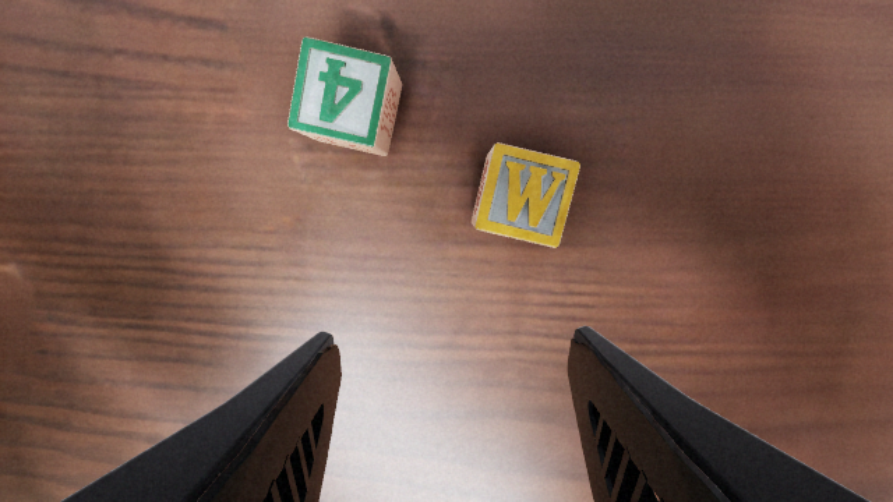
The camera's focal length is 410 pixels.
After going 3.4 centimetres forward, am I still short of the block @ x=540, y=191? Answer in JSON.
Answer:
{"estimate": true}
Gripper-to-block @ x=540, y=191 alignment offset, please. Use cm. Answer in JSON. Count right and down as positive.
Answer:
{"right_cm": 3.2, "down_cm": -1.7}
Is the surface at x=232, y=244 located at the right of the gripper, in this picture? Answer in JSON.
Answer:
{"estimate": false}
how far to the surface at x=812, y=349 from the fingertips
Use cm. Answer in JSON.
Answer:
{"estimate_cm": 17.3}
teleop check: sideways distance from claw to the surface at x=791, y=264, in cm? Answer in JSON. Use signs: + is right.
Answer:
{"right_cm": 14.2}
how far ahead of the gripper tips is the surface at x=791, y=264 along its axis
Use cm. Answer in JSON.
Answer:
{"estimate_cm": 7.1}
